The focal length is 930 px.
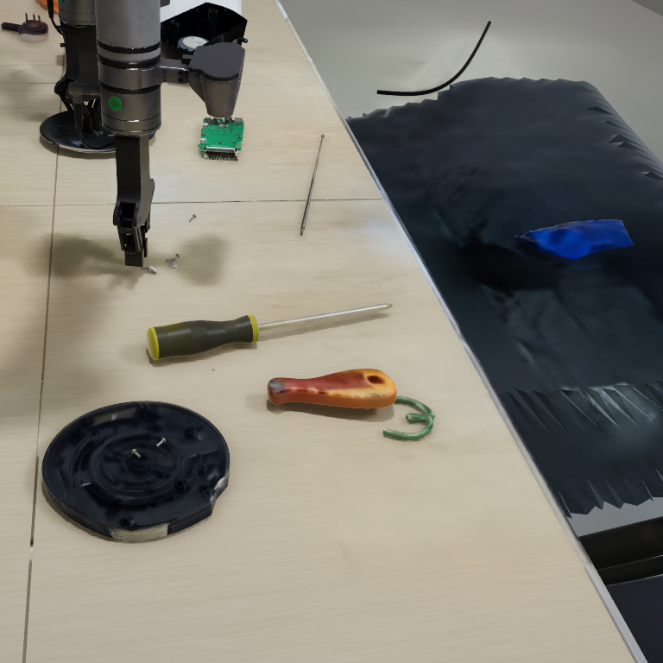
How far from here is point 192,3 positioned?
1578 millimetres

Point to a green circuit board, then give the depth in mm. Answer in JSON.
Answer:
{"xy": [217, 141], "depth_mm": 1253}

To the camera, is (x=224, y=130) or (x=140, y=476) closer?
(x=140, y=476)

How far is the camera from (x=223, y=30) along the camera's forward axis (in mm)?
1490

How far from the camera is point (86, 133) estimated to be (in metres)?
1.23

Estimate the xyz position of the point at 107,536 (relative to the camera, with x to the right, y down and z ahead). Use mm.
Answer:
(-163, 149, 674)

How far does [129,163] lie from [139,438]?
11.36 inches

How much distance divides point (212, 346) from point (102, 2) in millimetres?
318

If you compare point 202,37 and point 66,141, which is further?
point 202,37

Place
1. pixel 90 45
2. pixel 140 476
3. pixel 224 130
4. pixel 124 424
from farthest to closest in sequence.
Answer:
1. pixel 224 130
2. pixel 90 45
3. pixel 124 424
4. pixel 140 476

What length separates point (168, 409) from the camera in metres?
0.79

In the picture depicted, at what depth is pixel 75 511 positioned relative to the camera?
675 mm

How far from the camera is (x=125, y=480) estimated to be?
0.70 m

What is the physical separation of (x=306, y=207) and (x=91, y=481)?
20.26 inches

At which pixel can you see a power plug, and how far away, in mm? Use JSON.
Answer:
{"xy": [27, 29], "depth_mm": 1543}

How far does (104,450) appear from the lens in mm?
734

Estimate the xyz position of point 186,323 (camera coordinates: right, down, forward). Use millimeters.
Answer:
(-134, -8, 854)

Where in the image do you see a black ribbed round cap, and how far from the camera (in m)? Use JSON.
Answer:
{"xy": [110, 483], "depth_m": 0.708}

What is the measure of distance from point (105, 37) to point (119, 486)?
0.40 m

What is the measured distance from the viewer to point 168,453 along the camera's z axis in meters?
0.74
